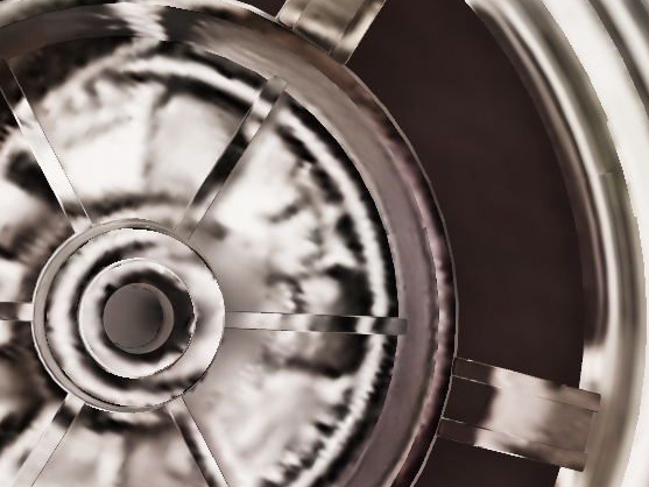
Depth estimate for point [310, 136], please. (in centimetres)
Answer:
approx. 28.1 cm
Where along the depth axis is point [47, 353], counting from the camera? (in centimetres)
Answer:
approx. 24.5 cm
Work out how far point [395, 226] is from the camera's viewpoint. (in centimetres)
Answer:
approx. 27.7 cm
